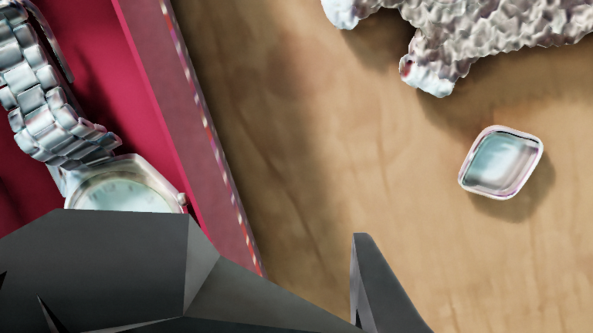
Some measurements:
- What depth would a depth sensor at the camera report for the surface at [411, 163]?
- 19.1 centimetres
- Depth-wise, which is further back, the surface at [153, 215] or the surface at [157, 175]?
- the surface at [157, 175]
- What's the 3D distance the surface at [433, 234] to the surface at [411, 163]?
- 2.4 centimetres
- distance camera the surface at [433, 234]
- 20.1 centimetres
